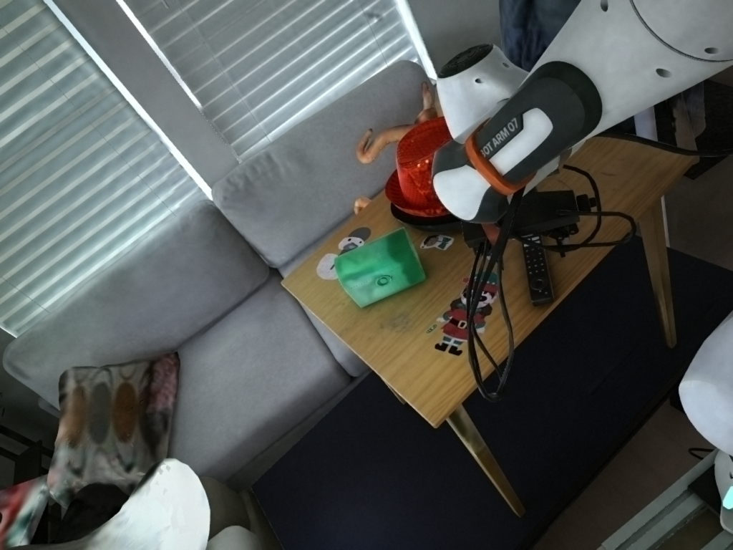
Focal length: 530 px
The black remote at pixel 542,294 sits 0.78 meters from the camera.
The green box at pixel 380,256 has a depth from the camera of 0.90 meters.
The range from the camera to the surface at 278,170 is 1.89 meters.
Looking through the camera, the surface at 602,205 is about 0.87 meters away.
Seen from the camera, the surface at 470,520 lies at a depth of 1.13 meters.
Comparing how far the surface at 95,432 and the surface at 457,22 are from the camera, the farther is the surface at 457,22.
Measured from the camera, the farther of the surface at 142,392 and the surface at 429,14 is the surface at 429,14.
